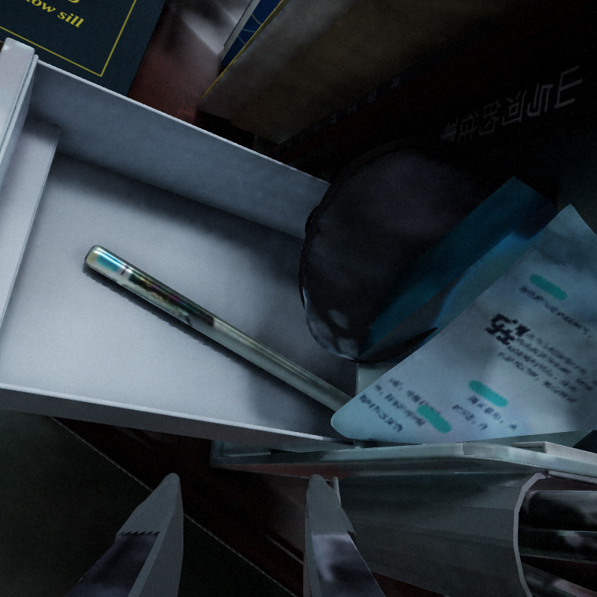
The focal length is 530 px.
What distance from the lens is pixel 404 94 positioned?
0.726 ft

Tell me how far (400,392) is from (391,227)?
6.1cm

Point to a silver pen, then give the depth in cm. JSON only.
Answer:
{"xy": [222, 331], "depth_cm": 23.1}

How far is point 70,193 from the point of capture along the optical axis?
0.223 m

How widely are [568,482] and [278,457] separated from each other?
0.113 meters

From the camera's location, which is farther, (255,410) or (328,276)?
(255,410)

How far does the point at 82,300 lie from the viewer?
0.213 meters

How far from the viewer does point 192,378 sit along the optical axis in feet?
0.751

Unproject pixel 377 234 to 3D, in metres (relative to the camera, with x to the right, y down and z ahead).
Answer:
(0.030, -0.024, 0.199)

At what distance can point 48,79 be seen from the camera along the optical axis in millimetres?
184

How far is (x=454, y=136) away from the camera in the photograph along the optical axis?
0.214 meters

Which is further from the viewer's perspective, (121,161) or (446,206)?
(121,161)

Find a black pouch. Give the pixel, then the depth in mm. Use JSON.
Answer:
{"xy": [420, 179], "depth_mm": 204}

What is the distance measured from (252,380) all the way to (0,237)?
0.118 meters

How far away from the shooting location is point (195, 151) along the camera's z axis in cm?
21.7

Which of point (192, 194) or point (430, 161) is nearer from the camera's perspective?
point (430, 161)

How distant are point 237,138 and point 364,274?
20.7 centimetres

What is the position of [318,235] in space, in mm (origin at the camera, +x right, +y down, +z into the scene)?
(8, -23, 197)

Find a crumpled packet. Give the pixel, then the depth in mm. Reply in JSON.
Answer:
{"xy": [562, 308], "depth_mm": 169}

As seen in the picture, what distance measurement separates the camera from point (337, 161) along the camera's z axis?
0.296 m
